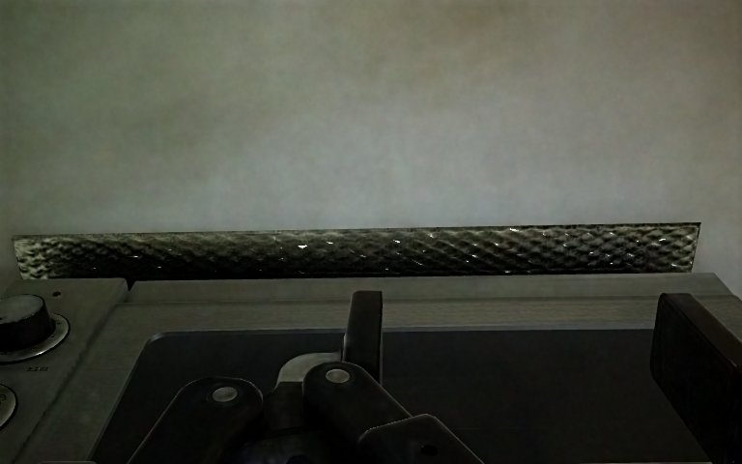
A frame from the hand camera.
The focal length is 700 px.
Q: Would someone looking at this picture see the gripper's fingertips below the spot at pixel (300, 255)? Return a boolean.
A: True
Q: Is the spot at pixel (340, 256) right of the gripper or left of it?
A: Left
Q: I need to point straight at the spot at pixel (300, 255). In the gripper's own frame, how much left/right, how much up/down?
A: 84 mm left and 80 mm down
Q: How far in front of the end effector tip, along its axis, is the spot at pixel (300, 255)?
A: Around 257 mm
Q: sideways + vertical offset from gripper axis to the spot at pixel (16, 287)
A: 243 mm left and 83 mm down
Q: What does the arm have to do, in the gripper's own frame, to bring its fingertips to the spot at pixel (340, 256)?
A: 59 mm left, 80 mm down and 257 mm forward
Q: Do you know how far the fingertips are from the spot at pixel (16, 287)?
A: Around 332 mm
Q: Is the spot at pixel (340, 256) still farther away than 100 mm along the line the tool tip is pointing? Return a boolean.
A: True
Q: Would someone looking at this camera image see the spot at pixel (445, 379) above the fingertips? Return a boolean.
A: False
